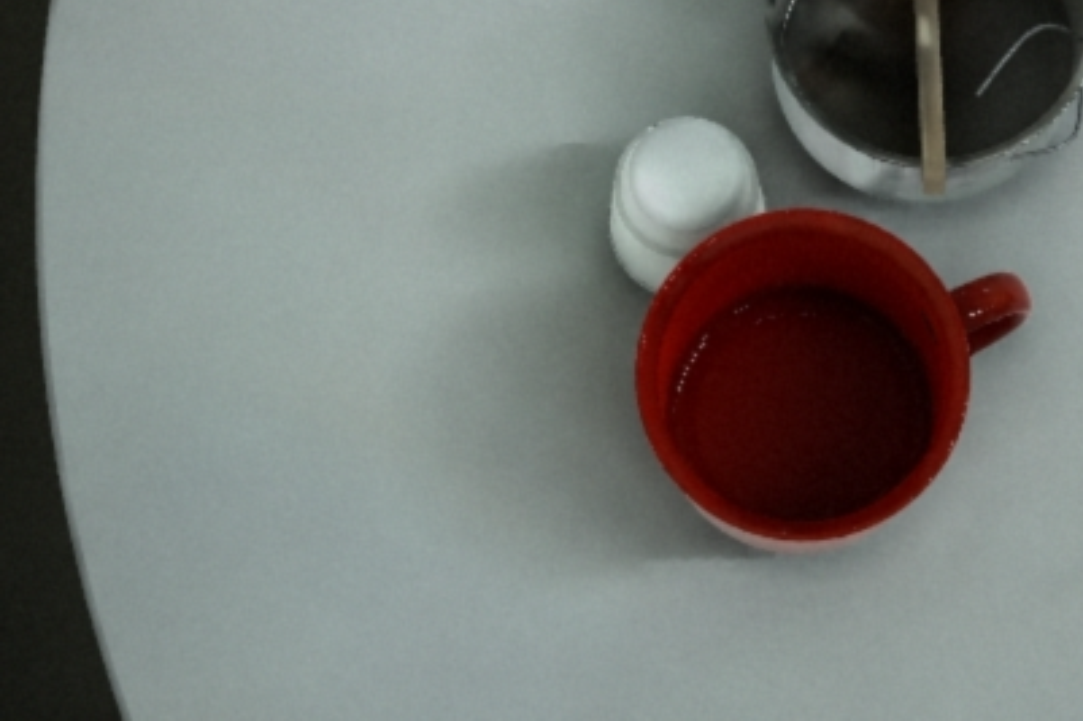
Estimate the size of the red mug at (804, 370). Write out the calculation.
Real size ≈ 9.3 cm
Edges: (715, 526), (885, 230)
Size in pixels = √((885 − 715)² + (526 − 230)²) = 341 px
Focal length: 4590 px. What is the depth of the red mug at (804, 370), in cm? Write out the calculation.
Depth = focal length × real size ÷ size in pixels = 4590 × 9.3 ÷ 341 = 125.2 cm
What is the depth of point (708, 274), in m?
1.261
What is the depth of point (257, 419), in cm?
132.2
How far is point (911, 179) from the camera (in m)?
1.295
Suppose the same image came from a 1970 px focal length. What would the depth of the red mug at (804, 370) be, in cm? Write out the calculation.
Depth = focal length × real size ÷ size in pixels = 1970 × 9.3 ÷ 341 = 53.7 cm
